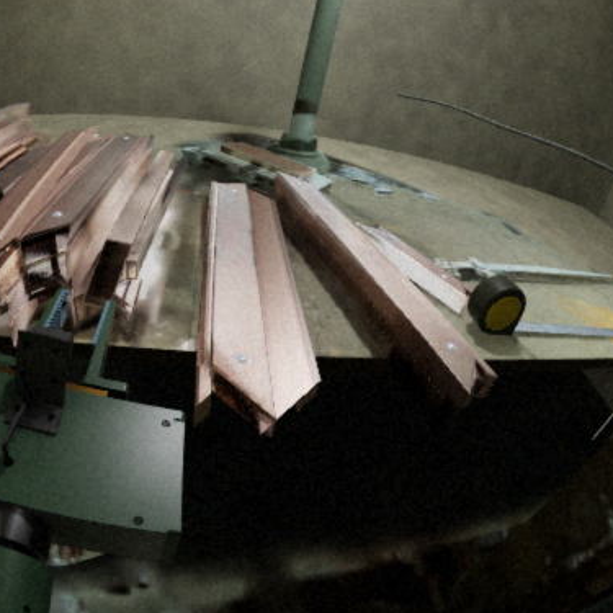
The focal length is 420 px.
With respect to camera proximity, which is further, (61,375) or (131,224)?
(131,224)

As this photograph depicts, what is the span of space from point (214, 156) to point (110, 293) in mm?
463

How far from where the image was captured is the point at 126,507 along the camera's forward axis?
0.153 m

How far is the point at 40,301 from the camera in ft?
1.044

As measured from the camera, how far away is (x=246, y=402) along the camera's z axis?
27.0 centimetres

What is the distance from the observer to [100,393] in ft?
0.651

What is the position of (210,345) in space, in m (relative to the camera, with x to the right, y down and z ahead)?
(-0.071, 0.029, 0.299)

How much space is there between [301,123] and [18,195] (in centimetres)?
56.5

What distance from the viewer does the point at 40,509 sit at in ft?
0.436

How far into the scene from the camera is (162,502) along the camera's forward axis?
0.162m

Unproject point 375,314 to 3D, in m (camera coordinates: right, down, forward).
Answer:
(0.063, 0.008, 0.379)

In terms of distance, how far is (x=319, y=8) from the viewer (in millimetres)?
612

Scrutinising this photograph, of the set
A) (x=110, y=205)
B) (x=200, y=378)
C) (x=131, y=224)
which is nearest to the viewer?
(x=200, y=378)

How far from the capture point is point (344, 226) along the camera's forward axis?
1.523ft

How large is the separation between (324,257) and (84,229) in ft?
0.846

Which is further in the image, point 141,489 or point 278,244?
point 278,244

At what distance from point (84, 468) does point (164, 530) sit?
0.150ft
